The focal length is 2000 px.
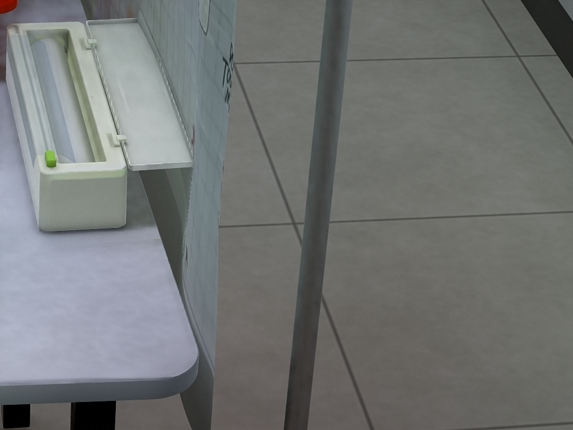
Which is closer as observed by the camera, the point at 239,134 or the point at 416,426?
the point at 416,426

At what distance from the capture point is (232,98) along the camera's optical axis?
12.761 feet

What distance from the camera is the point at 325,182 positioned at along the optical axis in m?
1.707

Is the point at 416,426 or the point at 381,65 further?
the point at 381,65

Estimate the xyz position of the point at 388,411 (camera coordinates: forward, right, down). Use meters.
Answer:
(3.081, 0.157, 0.303)

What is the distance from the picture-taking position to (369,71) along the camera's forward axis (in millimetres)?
4032

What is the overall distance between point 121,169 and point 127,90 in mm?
173

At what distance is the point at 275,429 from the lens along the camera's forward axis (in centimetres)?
302.1

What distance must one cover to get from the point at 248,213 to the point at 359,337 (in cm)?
40.3

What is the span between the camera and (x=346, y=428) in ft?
9.965

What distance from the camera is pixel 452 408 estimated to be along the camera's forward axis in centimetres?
310.1

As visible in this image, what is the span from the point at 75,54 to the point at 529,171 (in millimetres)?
1643

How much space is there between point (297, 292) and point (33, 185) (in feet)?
1.412

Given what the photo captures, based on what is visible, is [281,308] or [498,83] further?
[498,83]

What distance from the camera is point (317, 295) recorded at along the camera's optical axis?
5.812 feet

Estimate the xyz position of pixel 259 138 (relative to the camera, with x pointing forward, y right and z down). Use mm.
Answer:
(3768, -51, -145)

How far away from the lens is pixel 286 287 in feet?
10.987
